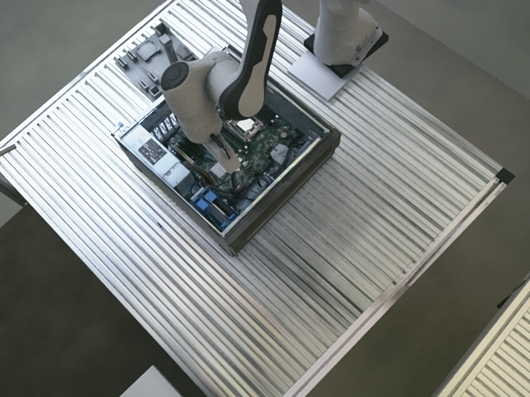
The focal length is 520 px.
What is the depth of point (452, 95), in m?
2.510
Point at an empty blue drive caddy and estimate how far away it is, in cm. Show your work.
Position in the image: (200, 204)
Opposite edges: (193, 199), (224, 227)
Span in pixels = sqrt((224 - 193)^2 + (227 - 199)^2) = 42 px
Actual span ≈ 11.1 cm
Depth = focal length * actual span / span in pixels = 520 * 11.1 / 42 = 137.4 cm
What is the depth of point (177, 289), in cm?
142.3
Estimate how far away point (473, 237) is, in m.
2.251
